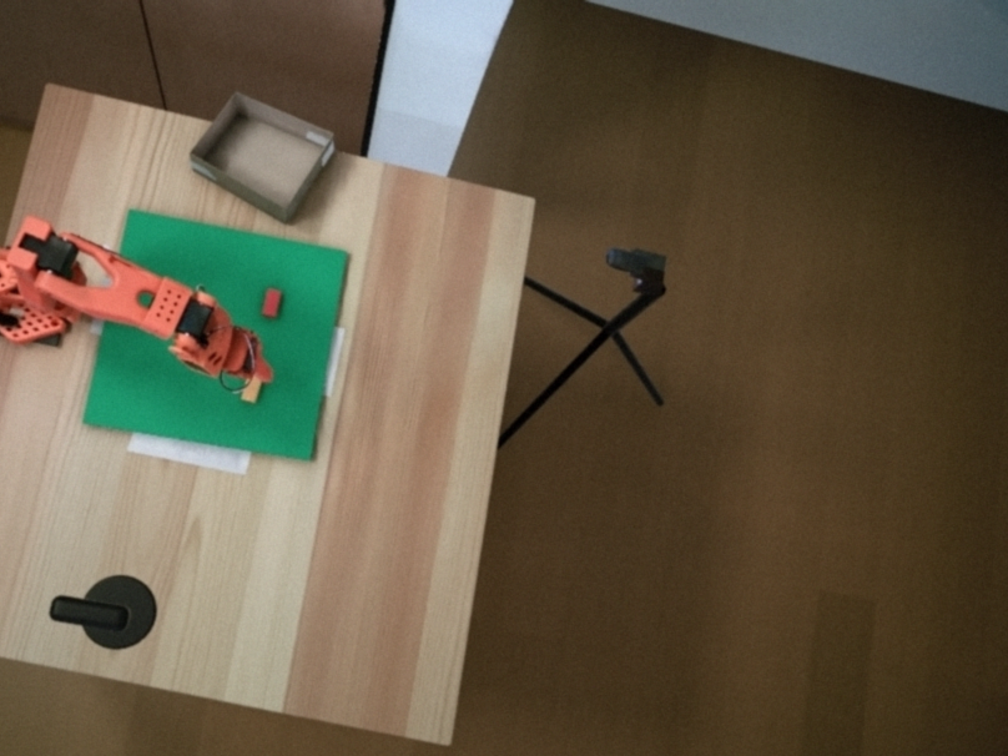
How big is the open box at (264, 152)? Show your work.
Actual size ≈ 13.1 cm
Endpoints: (212, 122), (312, 181)
Size in the image = √((312 - 212)² + (181 - 122)²) = 116 px
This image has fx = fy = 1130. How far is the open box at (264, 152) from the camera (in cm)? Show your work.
Depth = focal length · actual size / size in the image = 1130 · 13.1 / 116 = 127.6 cm
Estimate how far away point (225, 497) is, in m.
1.277
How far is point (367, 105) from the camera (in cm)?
168.5
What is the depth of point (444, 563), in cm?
130.9
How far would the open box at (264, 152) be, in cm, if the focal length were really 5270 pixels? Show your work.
Depth = focal length · actual size / size in the image = 5270 · 13.1 / 116 = 595.1 cm
